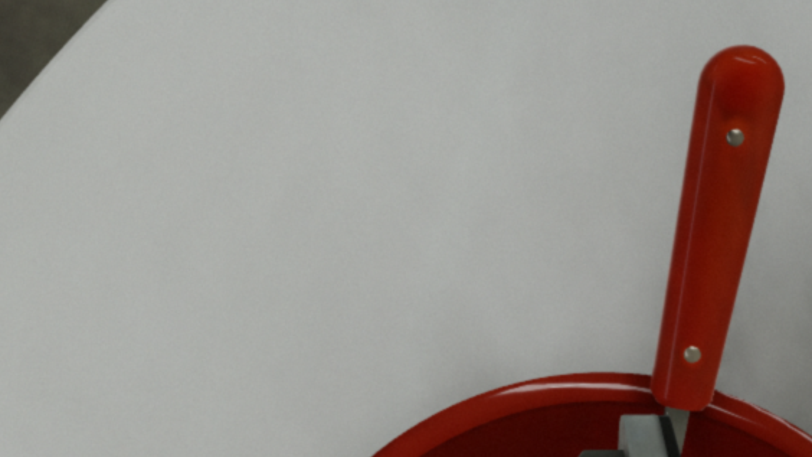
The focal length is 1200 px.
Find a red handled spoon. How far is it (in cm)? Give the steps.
Location: (729, 160)
Opposite edges: (674, 239), (745, 255)
Span in the image = sqrt((745 - 674)^2 + (255 - 239)^2) = 73 px
True span ≈ 1.5 cm
Distance from the camera = focal length * true span / span in the image = 1200 * 1.5 / 73 = 24.7 cm
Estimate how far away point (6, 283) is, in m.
0.330
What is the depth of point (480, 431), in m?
0.271
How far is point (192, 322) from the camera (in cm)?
32.8
